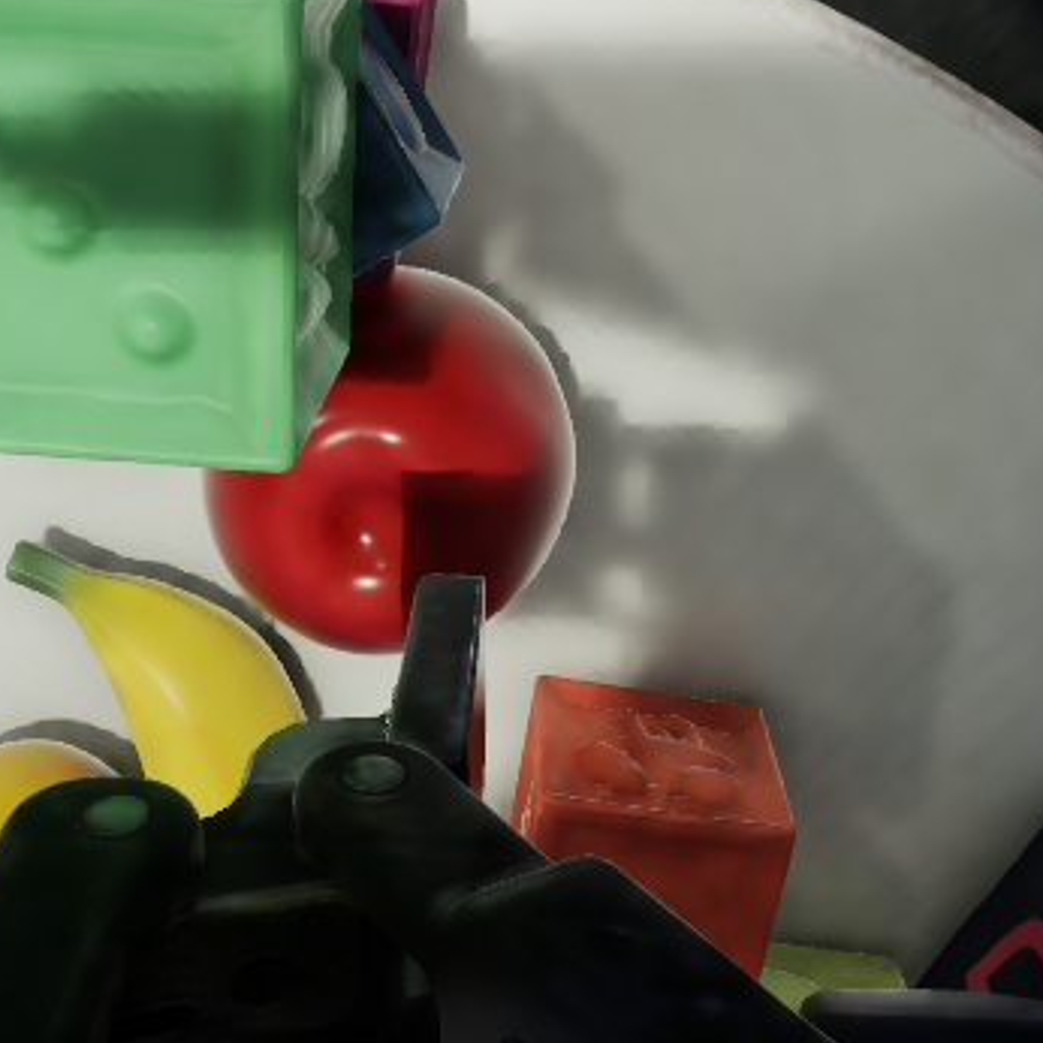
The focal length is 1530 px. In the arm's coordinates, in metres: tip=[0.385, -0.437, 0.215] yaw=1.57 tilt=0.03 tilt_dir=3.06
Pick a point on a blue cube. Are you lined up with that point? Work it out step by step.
Blue cube: pixel (399, 158)
Spot straight below the gripper: (698, 294)
Gap right in the image ≈ -0.054 m
Gap up in the image ≈ 0.043 m
Image right, in the arm's axes = (cos(yaw), sin(yaw)) = (cos(1.57), sin(1.57)) = (0.001, 1.000)
Image up, in the arm's axes = (-sin(yaw), cos(yaw)) = (-1.000, 0.001)
Move = gap right × image right + gap up × image up = -0.054 × (0.001, 1.000) + 0.043 × (-1.000, 0.001) = (-0.043, -0.054) m
New position = tip + move = (0.385, -0.437) + (-0.043, -0.054) = (0.342, -0.491) m
Distance to move = √((-0.043)² + (-0.054)²) = 0.069 m
Lined up (within 0.02 m)? 0.069 ≥ 0.02, so no
